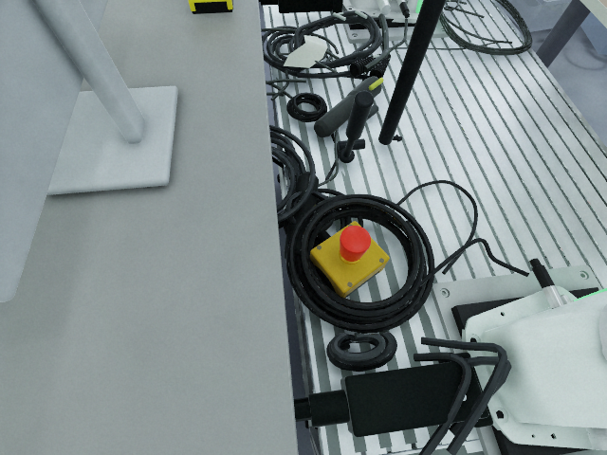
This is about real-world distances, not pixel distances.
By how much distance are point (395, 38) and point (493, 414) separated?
74.1 cm

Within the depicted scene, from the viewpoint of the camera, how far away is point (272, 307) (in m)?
0.35

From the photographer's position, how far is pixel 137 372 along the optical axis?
0.32 meters

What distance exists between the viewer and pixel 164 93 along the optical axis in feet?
1.61

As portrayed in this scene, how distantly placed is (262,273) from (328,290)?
0.309 feet

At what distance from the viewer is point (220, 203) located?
1.358ft

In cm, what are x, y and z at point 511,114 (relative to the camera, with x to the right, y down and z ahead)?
(41.1, -22.3, 62.4)

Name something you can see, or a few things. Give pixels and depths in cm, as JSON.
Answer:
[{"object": "dark grey cylindrical handle", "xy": [335, 119], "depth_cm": 56.5}]

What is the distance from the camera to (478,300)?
0.44 m

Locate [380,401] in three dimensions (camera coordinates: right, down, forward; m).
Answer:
(0.080, 0.180, 0.327)

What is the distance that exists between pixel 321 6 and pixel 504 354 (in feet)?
2.54

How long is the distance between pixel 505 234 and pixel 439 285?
0.506 ft

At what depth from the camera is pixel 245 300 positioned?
0.35 m

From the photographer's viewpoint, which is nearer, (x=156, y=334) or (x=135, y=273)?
(x=156, y=334)

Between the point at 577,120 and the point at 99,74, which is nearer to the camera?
the point at 99,74

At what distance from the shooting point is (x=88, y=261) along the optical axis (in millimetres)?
373

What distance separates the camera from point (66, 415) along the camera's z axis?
0.985 feet

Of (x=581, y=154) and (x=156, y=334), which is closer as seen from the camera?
(x=156, y=334)
